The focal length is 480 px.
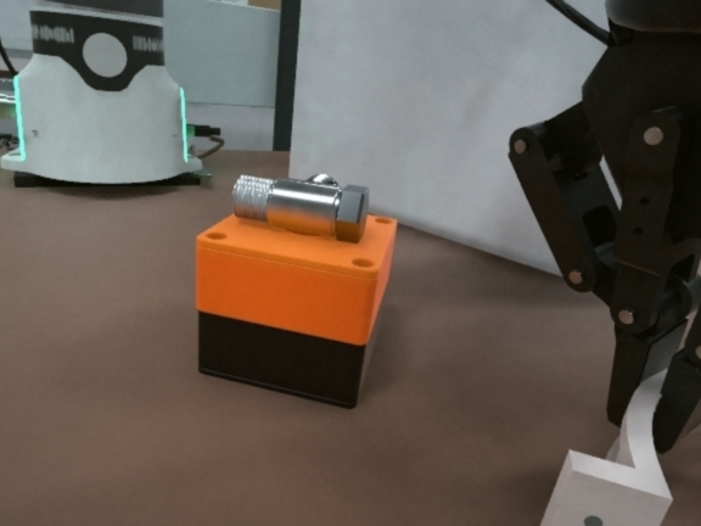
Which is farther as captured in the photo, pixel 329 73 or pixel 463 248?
pixel 329 73

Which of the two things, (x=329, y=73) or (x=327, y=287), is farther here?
(x=329, y=73)

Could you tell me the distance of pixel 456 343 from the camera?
269 millimetres

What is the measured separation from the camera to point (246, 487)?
16.1 cm

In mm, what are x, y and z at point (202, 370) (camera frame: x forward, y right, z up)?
(213, -66, -48)

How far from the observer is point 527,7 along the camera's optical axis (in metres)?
0.347

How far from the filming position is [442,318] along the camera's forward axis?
0.970 ft

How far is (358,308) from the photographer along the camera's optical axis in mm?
187

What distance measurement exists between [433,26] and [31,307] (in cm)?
34.9

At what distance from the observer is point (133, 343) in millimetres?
229

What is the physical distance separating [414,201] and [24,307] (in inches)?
12.17

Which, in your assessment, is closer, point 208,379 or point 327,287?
point 327,287

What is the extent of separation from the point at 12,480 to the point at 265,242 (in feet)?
0.383

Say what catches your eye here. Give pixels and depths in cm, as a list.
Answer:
- orange black block (304,312): 19.2 cm
- silver metal fitting (332,207): 19.8 cm

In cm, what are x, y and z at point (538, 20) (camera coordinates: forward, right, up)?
(34.4, 13.0, 16.9)

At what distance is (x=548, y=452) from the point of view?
0.198 metres

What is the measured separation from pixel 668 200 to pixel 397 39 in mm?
336

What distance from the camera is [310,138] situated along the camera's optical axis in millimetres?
501
